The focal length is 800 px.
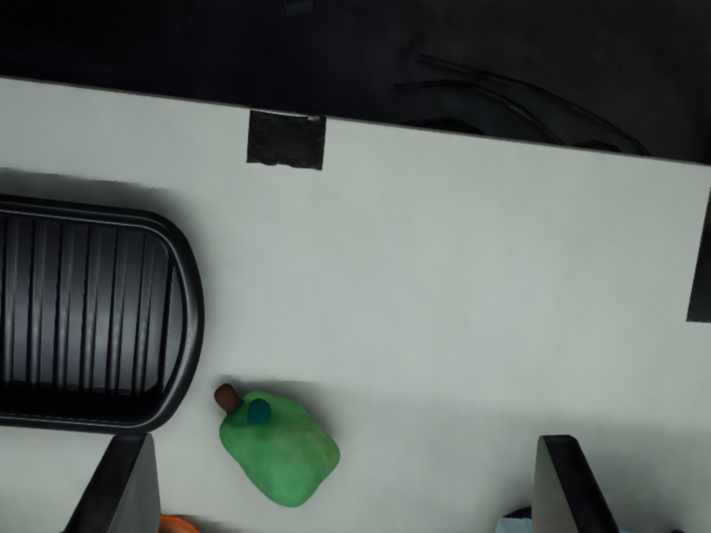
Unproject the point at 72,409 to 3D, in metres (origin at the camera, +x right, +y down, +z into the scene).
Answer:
(-0.188, 0.095, 0.530)

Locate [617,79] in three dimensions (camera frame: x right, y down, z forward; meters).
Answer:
(0.437, -0.313, 1.332)

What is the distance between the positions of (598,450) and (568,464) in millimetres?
501

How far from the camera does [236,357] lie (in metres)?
0.557

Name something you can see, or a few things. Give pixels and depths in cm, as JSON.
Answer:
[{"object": "pear toy", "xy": [301, 444], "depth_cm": 52.2}]

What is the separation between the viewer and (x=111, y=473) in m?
0.136

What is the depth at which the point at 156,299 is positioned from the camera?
53.9cm

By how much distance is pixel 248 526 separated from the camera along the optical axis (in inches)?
23.31

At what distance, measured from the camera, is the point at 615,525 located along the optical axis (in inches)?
4.88

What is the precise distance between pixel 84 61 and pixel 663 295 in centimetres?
98.6

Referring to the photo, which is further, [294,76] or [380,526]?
[294,76]

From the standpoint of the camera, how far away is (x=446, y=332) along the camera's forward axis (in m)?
0.568

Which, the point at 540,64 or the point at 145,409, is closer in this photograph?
the point at 145,409

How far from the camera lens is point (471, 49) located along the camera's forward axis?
1.296 metres

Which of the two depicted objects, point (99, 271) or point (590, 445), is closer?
point (99, 271)

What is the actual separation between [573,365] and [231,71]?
2.822 ft

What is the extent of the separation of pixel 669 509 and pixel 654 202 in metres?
0.247

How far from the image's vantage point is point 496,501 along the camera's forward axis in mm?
607
